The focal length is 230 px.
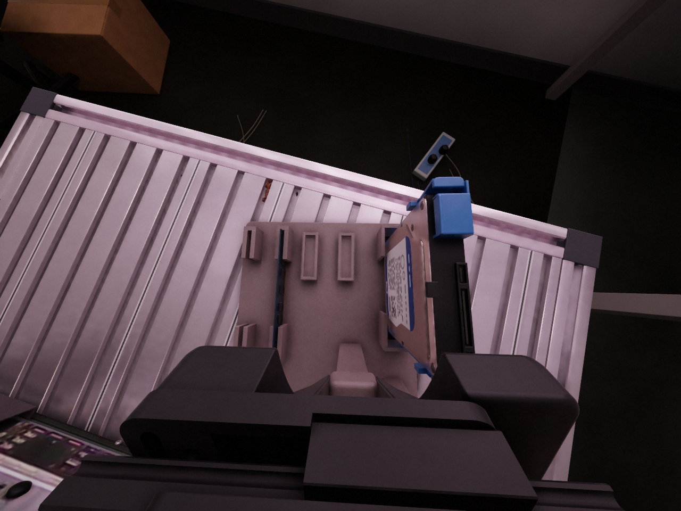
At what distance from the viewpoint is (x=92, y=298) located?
287 mm

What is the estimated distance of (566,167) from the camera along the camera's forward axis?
1122 mm

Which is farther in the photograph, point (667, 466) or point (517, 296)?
point (667, 466)

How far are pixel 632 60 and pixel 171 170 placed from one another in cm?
184.0

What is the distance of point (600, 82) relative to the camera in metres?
1.111

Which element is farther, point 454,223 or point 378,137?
point 378,137

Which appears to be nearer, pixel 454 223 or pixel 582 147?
pixel 454 223

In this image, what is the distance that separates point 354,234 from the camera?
281 millimetres

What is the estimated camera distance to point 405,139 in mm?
1169

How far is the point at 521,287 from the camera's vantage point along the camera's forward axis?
0.271 metres

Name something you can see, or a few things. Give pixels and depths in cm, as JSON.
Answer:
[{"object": "white blue box", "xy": [436, 150], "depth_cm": 111.7}, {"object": "disk", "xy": [420, 322], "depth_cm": 13.7}, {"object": "memory module", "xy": [277, 315], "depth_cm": 24.6}]

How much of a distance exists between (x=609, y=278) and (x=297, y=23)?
203.2 cm

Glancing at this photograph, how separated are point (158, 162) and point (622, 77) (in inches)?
74.69

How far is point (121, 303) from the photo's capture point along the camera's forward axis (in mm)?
283

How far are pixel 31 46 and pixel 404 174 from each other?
1.802 metres

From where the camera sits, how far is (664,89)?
106.5cm

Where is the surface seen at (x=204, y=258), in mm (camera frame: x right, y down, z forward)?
(-172, 4, 288)

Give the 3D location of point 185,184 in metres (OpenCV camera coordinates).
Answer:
(-0.206, -0.094, 0.303)
